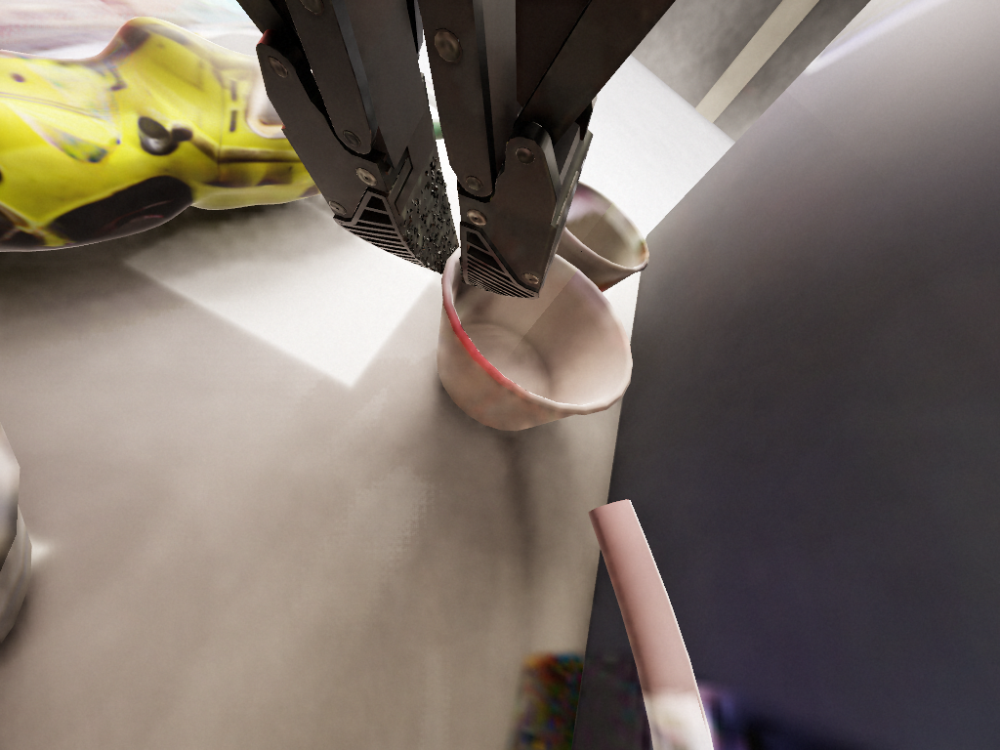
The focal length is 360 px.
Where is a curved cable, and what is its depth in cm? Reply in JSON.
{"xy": [610, 523], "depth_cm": 8.2}
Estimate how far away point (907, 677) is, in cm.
6.6
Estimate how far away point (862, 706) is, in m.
0.07
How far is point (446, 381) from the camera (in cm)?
15.5
